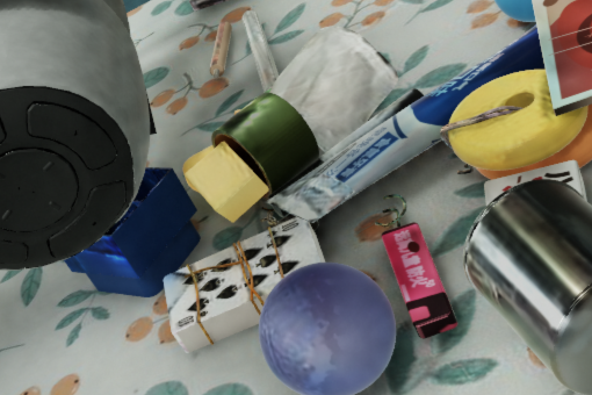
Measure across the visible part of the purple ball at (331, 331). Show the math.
Real span ≈ 6.4 cm
Edge pixels: (258, 331), (395, 331)
Span in the image = 395 - 258 = 137 px
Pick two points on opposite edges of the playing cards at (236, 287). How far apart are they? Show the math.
Real span ≈ 9.4 cm
Edge pixels: (169, 318), (320, 249)
Span in the image = √((320 - 169)² + (318 - 249)²) = 166 px
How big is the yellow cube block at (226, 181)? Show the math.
Real span ≈ 4.4 cm
Edge pixels: (204, 157), (249, 207)
Span in the image = √((249 - 204)² + (207 - 157)²) = 67 px
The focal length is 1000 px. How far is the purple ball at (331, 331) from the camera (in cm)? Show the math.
Distance = focal length · real span / span in the image = 1000 · 6.4 / 137 = 46.7 cm
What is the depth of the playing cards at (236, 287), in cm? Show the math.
Distance = focal length · real span / span in the image = 1000 · 9.4 / 166 = 56.6 cm
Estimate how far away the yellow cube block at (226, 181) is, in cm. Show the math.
Distance = focal length · real span / span in the image = 1000 · 4.4 / 67 = 65.7 cm
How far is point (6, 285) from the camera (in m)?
0.711
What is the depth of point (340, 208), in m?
0.606
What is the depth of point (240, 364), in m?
0.537
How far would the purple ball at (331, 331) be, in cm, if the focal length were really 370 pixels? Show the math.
Distance = focal length · real span / span in the image = 370 · 6.4 / 137 = 17.3 cm
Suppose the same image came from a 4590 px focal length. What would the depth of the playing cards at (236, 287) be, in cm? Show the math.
Distance = focal length · real span / span in the image = 4590 · 9.4 / 166 = 259.9 cm
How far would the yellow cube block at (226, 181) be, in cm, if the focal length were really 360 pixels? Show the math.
Distance = focal length · real span / span in the image = 360 · 4.4 / 67 = 23.6 cm
